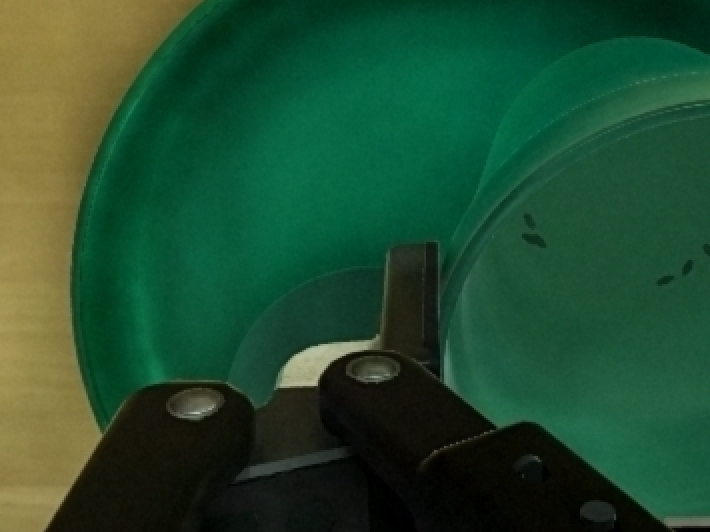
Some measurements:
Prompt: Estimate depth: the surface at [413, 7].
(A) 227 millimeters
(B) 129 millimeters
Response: (A)

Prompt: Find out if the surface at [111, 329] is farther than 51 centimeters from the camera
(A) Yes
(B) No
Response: (B)

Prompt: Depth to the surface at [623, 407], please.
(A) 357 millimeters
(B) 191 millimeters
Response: (B)

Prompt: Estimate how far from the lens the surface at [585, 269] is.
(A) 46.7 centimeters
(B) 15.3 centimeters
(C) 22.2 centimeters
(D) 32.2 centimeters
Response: (C)

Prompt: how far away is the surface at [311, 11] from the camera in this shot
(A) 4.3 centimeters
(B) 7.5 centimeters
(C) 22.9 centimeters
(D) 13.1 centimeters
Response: (C)

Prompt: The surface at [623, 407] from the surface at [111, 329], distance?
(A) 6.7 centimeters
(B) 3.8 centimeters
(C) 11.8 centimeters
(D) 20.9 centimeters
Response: (C)

